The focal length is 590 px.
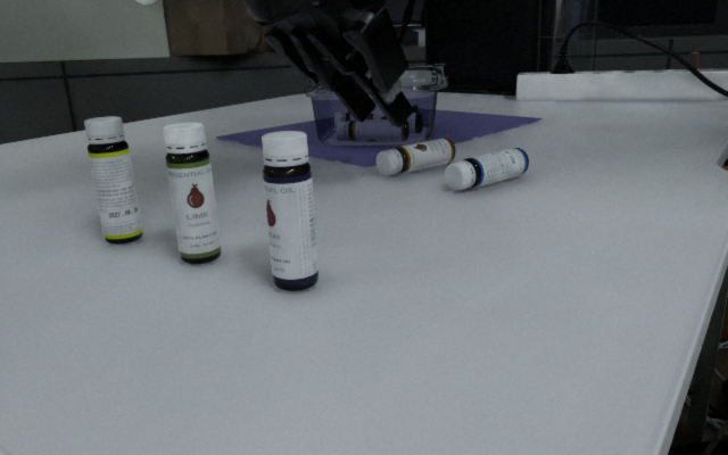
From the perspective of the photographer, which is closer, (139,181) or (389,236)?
(389,236)

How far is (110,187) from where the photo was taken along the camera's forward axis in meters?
0.362

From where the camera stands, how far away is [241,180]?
52.8 cm

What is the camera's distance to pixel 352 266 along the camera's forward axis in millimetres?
329

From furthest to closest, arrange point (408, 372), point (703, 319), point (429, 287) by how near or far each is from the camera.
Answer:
point (429, 287) > point (703, 319) > point (408, 372)

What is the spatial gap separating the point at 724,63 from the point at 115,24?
6.410ft

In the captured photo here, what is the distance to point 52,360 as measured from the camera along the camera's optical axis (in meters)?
0.246

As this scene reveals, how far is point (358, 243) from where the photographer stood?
36.2 cm

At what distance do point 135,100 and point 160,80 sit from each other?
4.61 inches

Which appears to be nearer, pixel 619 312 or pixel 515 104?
pixel 619 312

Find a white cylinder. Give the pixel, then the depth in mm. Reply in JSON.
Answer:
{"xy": [190, 228], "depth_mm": 330}

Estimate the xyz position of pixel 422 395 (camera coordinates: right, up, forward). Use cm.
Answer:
(2.1, -6.0, 21.3)

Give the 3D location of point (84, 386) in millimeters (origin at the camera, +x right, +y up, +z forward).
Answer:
(-107, -61, 226)

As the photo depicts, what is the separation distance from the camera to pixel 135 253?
0.362 metres

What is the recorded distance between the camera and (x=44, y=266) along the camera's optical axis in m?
0.346

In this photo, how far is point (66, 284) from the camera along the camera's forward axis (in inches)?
12.59

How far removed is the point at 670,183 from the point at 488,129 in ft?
0.915

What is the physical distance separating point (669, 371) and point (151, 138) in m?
0.684

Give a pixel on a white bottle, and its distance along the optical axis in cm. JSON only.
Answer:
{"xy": [414, 158], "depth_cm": 51.9}

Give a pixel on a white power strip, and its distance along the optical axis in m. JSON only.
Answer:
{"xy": [629, 83], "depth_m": 0.910}
